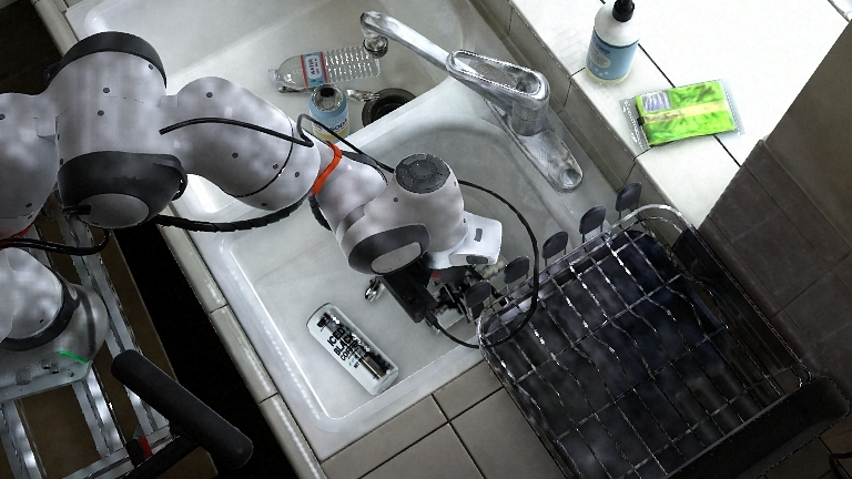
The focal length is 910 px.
Seen from the camera, the plastic bottle located at (x=308, y=72) lies at a depth of 1.6 m.
Looking at the soap pump bottle located at (x=610, y=38) and the can located at (x=322, y=328), what sits nearer the lens is the soap pump bottle.
